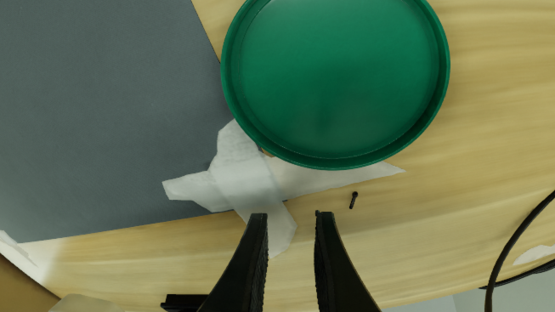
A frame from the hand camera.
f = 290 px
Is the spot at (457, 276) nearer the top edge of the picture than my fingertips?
no
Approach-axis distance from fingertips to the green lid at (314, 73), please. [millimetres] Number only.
27
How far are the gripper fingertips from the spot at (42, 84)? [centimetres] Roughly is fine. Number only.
15
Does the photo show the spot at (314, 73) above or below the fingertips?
above
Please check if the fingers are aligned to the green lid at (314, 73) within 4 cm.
no
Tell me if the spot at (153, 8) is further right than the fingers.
no
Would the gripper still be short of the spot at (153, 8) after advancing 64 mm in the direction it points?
no
